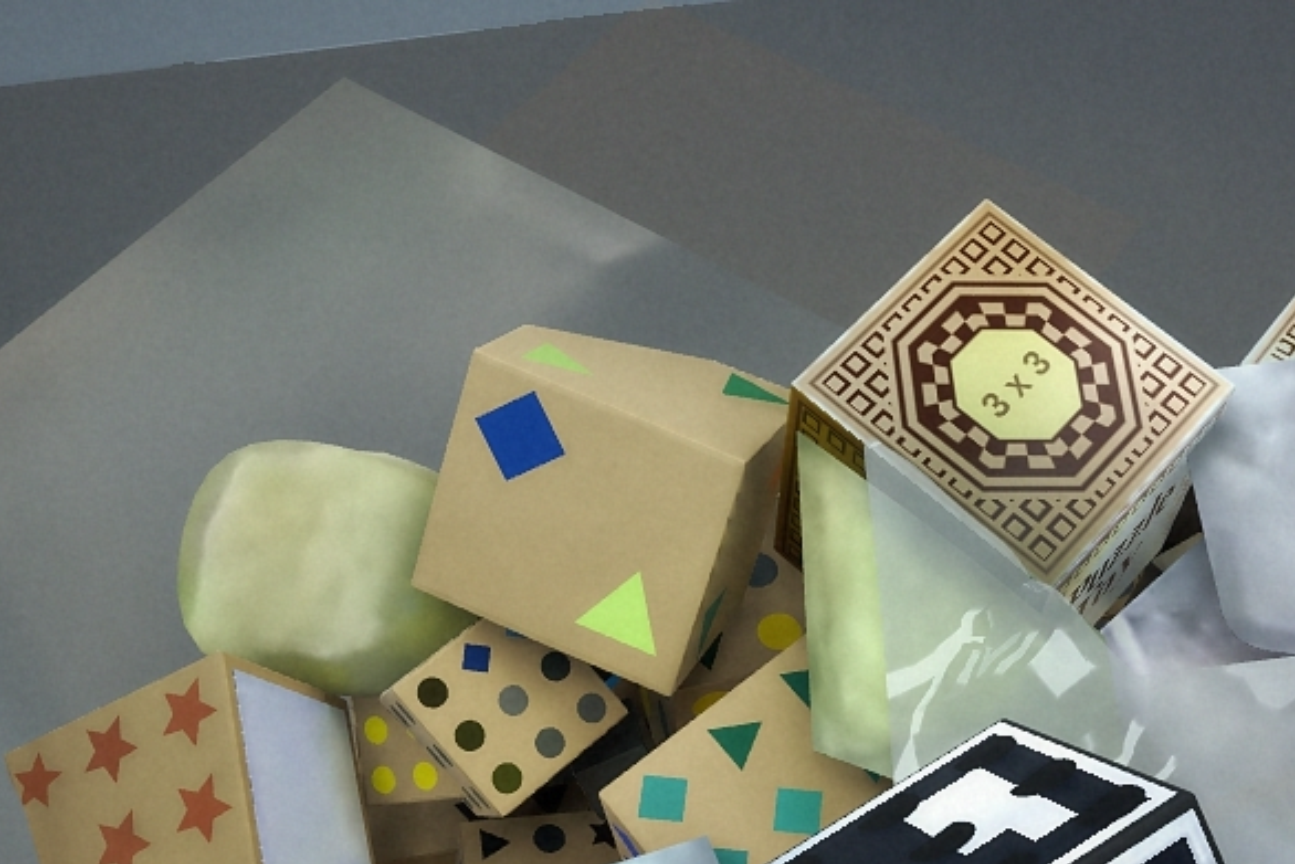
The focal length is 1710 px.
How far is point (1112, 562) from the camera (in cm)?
34.8
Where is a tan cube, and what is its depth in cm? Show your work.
Location: (593, 544)
Opposite edges: (551, 647), (650, 349)
Apparent size = sqrt((650 - 551)^2 + (647 - 349)^2) = 314 px
Real size ≈ 7.0 cm
Depth = focal length * real size / apparent size = 1710 * 7.0 / 314 = 38.1 cm
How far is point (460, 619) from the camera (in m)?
0.371
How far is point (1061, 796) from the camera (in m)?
0.252
